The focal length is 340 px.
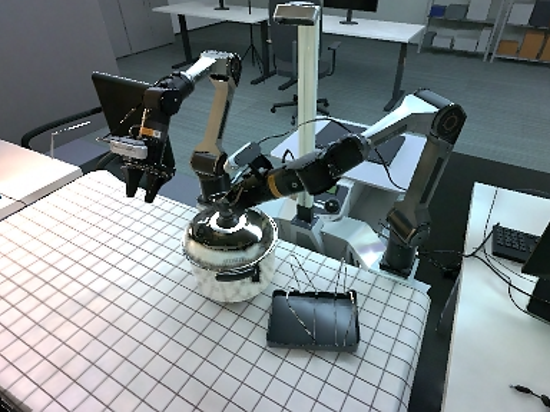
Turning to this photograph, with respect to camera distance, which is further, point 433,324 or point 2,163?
point 433,324

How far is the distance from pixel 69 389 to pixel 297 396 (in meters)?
0.433

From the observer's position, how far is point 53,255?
3.220 ft

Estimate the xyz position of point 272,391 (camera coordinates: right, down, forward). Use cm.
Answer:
(-0.2, 35.5, 66.2)

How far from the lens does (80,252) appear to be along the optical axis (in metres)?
0.986

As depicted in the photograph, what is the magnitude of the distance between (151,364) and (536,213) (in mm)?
1174

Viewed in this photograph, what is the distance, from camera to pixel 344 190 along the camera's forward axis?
3.648 feet

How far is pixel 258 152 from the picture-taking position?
2.183ft

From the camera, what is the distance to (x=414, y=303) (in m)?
0.798

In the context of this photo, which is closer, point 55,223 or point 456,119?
point 456,119

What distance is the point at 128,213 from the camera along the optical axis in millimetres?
1114

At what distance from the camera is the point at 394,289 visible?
83.3 cm

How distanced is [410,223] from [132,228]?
2.580ft

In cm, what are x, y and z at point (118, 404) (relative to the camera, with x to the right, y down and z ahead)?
(-28.7, 36.7, 66.3)

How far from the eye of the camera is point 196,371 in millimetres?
702

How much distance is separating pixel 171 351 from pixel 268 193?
0.396m

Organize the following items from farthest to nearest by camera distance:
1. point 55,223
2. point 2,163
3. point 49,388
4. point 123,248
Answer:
point 2,163 → point 55,223 → point 123,248 → point 49,388

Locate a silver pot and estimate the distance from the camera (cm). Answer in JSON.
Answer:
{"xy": [229, 288], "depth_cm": 78.7}

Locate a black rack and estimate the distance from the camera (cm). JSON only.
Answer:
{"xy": [327, 314], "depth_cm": 78.7}
